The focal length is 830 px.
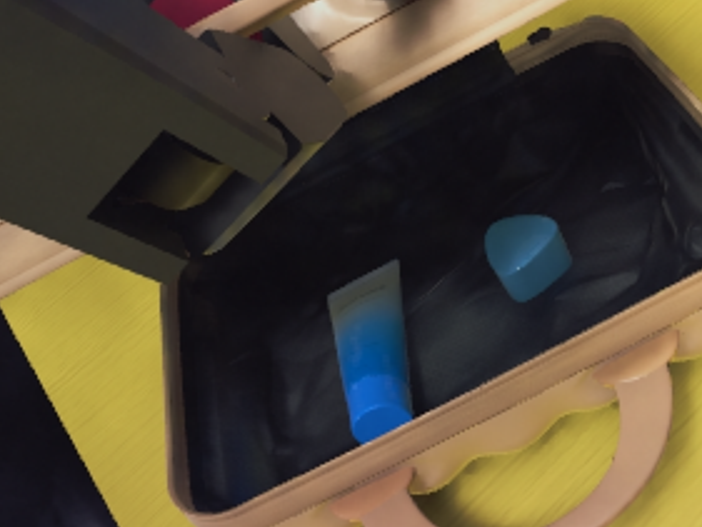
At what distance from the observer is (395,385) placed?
1.387 feet

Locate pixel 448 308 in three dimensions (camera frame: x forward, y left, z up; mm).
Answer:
(468, -57, -26)

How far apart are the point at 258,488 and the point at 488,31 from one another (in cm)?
27.6

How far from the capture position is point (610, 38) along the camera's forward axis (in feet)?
1.57

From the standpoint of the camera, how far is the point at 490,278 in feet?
1.52

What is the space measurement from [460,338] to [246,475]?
5.23 inches

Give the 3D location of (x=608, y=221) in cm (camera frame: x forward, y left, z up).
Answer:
(45.4, -14.7, 2.5)

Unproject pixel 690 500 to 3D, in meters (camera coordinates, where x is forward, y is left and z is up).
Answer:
(0.336, -0.149, -0.105)

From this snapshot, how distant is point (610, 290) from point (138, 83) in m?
0.32

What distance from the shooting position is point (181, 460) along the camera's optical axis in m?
0.43

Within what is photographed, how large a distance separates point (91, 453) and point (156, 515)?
0.272ft

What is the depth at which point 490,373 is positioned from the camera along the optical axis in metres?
0.43

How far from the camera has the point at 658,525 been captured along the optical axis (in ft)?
1.10

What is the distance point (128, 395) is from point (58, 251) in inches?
11.21

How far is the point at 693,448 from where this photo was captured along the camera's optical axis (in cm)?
35.0

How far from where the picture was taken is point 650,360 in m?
0.34

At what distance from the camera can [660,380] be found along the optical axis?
1.092 ft
